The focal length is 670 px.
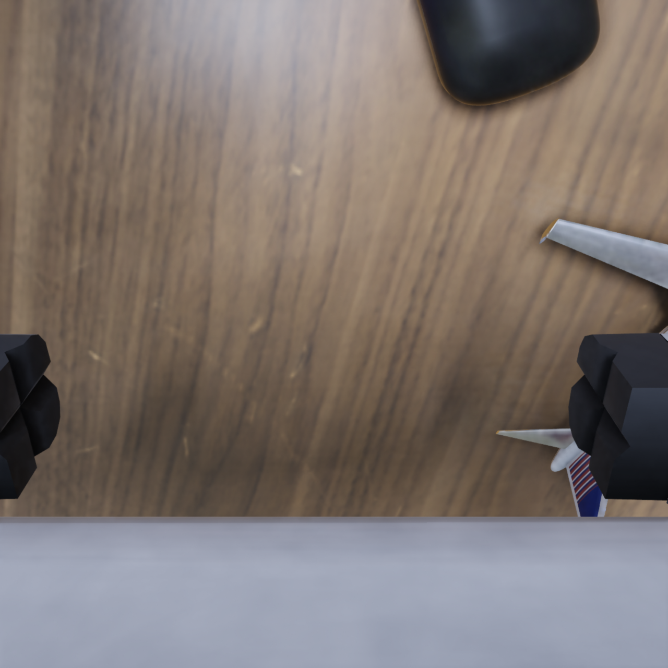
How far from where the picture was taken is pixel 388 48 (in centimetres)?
18.0

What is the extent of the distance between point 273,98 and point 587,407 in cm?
12.9

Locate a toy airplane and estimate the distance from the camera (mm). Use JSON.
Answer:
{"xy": [655, 265], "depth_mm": 195}

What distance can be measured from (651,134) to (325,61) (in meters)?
0.10

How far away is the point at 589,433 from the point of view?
0.10 meters

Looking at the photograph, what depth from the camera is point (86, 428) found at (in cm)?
23.9

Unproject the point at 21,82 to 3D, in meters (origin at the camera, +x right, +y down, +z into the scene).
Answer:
(-0.086, -0.069, 0.184)

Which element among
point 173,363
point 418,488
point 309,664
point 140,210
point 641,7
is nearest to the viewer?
point 309,664

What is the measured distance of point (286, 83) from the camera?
7.25 inches

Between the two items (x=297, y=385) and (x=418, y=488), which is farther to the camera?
(x=418, y=488)

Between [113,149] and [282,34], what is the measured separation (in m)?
0.06

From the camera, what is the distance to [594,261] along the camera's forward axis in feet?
0.69

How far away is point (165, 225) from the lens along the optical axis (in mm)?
203

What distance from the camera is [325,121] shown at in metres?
0.19

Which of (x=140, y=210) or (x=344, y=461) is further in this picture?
(x=344, y=461)

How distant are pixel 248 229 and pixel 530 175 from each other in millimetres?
86

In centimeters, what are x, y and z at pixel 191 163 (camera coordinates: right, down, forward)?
(-4.1, -5.0, 19.4)

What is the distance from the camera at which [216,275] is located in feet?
0.69
